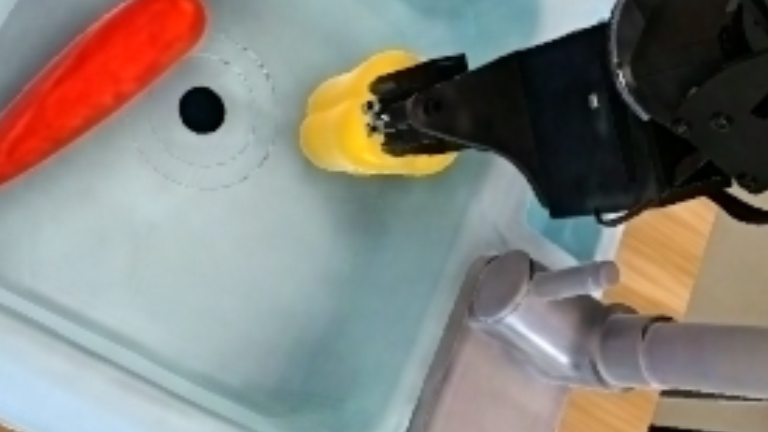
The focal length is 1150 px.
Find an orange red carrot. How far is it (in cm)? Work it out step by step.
Location: (155, 23)
Opposite edges: (42, 71), (89, 131)
Apparent size = sqrt((89 - 42)**2 + (131 - 71)**2) = 76 px
Actual size ~ 2.5 cm
Depth = focal length * actual size / apparent size = 1150 * 2.5 / 76 = 37.8 cm
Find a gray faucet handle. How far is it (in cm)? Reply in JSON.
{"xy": [491, 295], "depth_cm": 36.5}
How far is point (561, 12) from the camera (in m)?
0.44
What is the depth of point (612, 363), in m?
0.36
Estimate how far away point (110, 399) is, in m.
0.33
